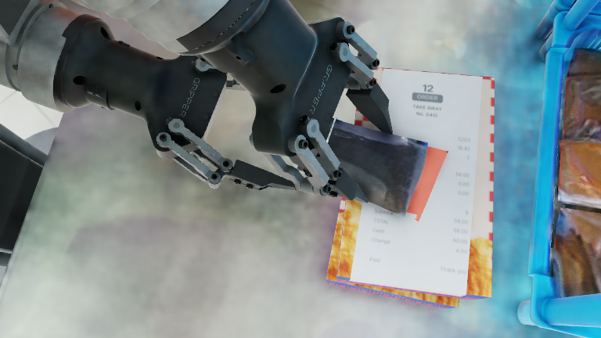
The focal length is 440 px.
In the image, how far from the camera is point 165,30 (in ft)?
0.599

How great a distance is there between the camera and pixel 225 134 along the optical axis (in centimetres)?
48.7

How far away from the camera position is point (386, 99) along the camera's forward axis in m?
0.324

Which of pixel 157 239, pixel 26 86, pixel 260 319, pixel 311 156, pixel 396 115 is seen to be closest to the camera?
pixel 311 156

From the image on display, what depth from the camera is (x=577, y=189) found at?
15.82 inches

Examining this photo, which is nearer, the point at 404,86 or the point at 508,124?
the point at 404,86

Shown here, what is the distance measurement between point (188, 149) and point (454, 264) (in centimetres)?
21.6

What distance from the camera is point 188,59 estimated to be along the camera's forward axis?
340 millimetres

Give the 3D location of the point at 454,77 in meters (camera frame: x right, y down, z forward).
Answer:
(0.129, -0.076, 0.371)

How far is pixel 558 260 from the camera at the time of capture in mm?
401

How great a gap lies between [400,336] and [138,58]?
0.327 m

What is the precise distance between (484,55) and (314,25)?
0.312m

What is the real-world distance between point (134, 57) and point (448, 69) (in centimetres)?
33.2

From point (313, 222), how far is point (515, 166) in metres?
0.214

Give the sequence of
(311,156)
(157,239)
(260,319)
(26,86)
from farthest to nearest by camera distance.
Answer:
(157,239) → (260,319) → (26,86) → (311,156)

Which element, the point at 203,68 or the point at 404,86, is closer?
the point at 203,68

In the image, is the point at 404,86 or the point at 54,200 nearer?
the point at 404,86

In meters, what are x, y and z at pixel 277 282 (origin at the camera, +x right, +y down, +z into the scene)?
(-0.023, 0.111, 0.433)

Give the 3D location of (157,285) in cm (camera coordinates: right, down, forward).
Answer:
(-14.2, 11.6, 44.1)

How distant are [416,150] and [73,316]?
1.195 feet

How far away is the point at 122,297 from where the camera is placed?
44.0 cm

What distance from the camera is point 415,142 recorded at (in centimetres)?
34.9

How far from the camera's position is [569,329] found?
0.350 meters
